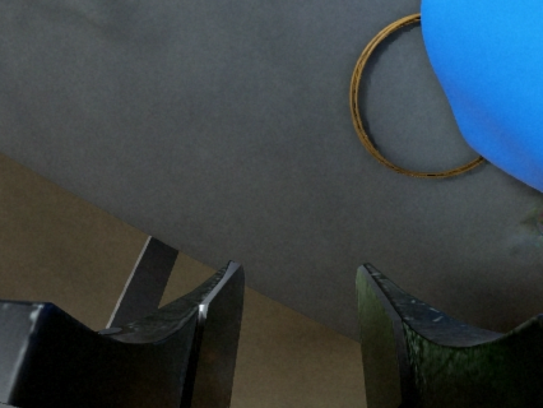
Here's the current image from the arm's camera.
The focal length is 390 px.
From this vantage point, how far off is the coiled strands near [353, 83]? -> Approx. 245 mm
What's the distance to the spot at pixel [287, 332] from the camera position? -> Approx. 1125 mm
From the camera, how far is the spot at pixel [17, 202]? -> Approx. 934 mm
